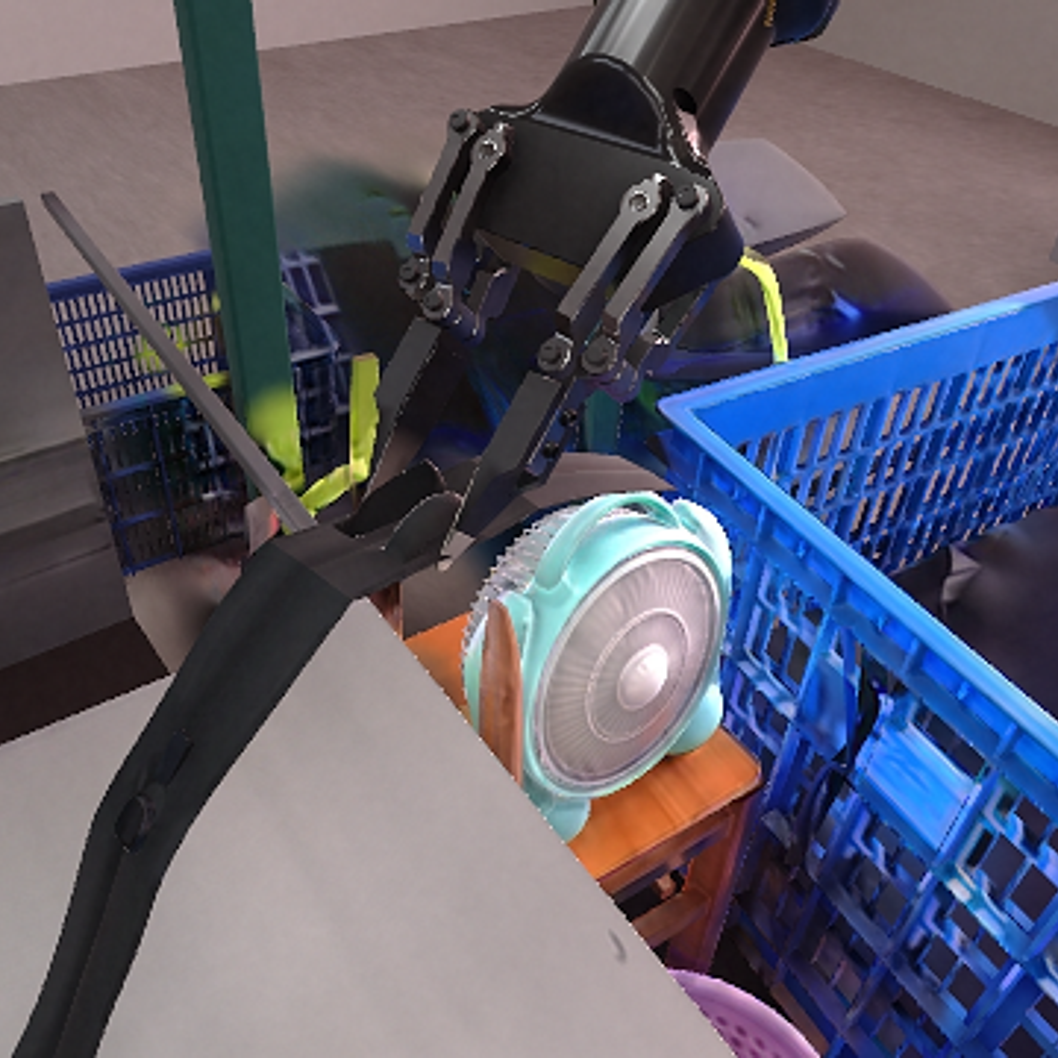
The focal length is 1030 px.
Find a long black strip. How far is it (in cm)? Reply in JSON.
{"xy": [189, 765], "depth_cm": 26.0}
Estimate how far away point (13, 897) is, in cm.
37.7
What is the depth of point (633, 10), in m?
0.275
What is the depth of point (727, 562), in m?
0.786
